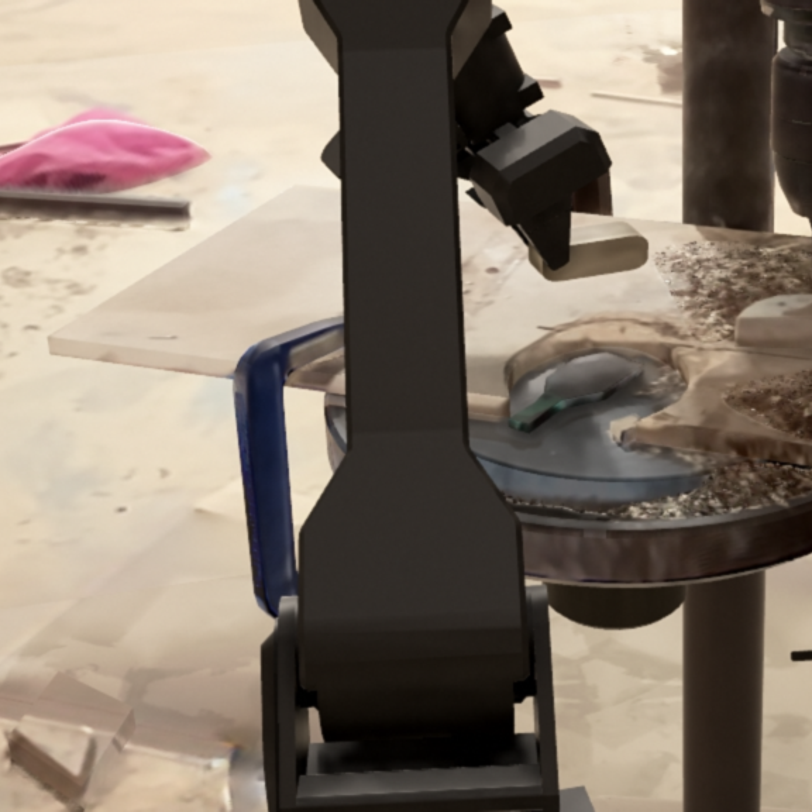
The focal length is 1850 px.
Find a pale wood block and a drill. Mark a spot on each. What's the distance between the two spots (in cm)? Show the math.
Pale wood block: pixel (598, 240), depth ≈ 101.1 cm
Drill: pixel (808, 152), depth ≈ 93.1 cm
Difference in the image plane ≈ 10.9 cm
Depth difference = 101.1 - 93.1 = 8.0 cm
Straight-line distance = sqrt(difference in the image plane^2 + depth difference^2) = sqrt(10.9^2 + 8.0^2) = 13.5 cm
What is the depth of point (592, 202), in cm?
137.3
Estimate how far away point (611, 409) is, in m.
0.98
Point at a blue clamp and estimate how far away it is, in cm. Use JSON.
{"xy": [262, 467], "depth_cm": 100.5}
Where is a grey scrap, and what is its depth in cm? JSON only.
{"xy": [594, 378], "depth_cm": 100.1}
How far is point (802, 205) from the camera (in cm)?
95.3
